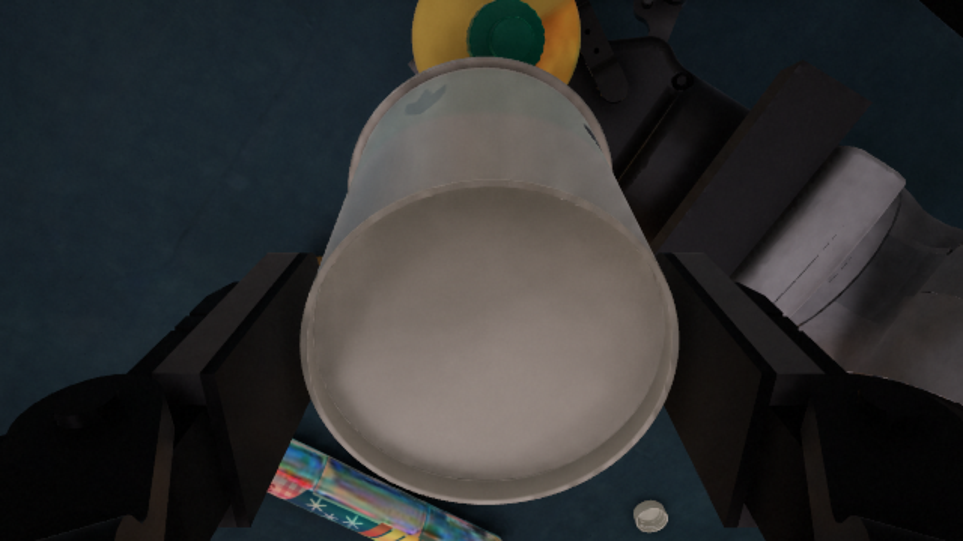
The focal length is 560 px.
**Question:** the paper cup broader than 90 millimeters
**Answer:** Nope

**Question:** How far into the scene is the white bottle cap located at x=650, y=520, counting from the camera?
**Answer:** Its depth is about 529 millimeters.

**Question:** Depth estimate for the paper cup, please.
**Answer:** Estimated at 78 millimeters.

